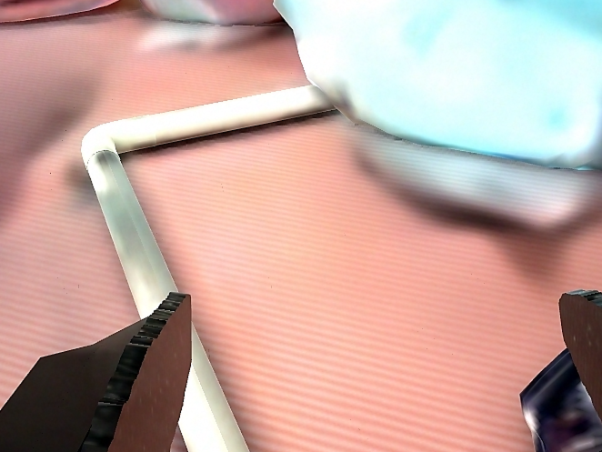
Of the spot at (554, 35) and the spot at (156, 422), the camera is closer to the spot at (156, 422).
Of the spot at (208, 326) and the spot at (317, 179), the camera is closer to the spot at (208, 326).
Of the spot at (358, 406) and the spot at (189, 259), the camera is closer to the spot at (358, 406).
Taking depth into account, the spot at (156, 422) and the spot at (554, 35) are 44cm apart.
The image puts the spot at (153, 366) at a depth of 10cm.
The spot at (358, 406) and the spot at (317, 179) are 21cm apart.
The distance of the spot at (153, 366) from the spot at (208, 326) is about 29cm.
